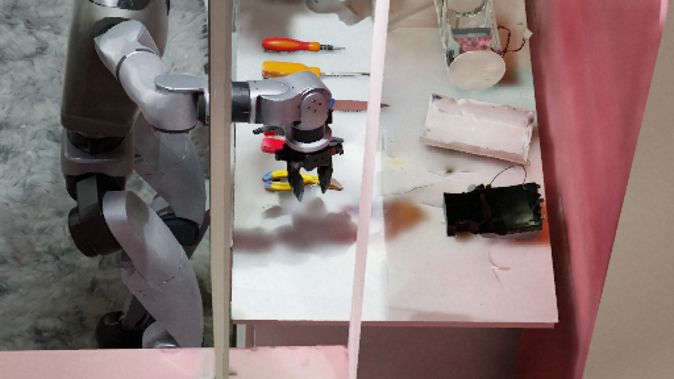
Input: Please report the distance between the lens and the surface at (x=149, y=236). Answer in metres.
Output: Around 3.38 m.
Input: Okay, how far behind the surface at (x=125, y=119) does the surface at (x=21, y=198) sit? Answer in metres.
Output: Around 1.02 m.
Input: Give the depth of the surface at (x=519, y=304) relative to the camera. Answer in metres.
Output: Around 3.09 m.
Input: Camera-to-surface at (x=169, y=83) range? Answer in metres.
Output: Around 2.89 m.
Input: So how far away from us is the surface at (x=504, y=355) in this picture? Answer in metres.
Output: Around 3.42 m.
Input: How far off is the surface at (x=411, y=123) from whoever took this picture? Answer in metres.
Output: Around 3.31 m.
